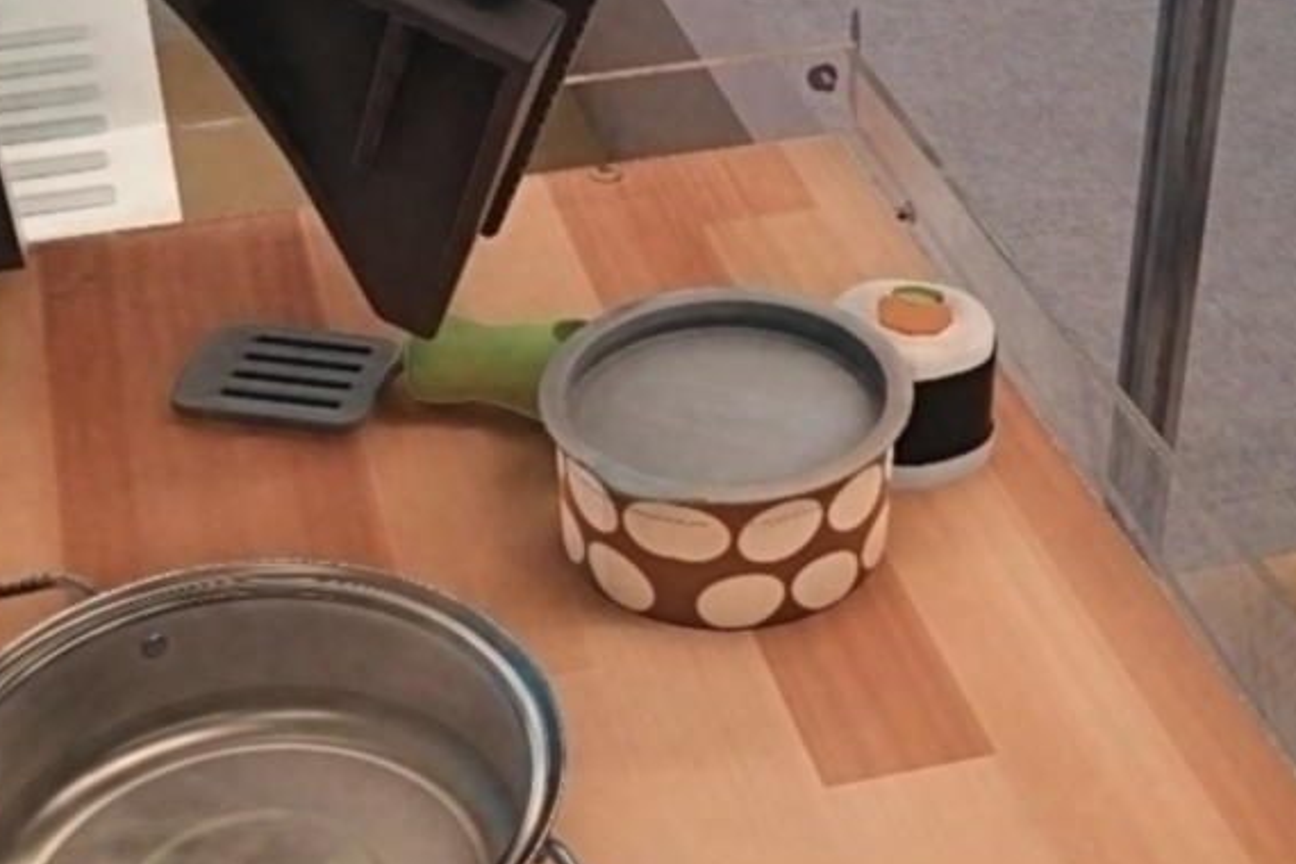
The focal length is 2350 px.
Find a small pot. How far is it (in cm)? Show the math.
Position in the image: (781, 405)
Opposite edges: (557, 458), (891, 458)
Apparent size = 891 - 557 = 334 px
Physical size ≈ 6.0 cm
Distance = focal length · physical size / apparent size = 2350 · 6.0 / 334 = 42.2 cm
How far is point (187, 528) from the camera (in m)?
0.447
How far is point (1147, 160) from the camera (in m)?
0.872
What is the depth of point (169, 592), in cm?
38.5
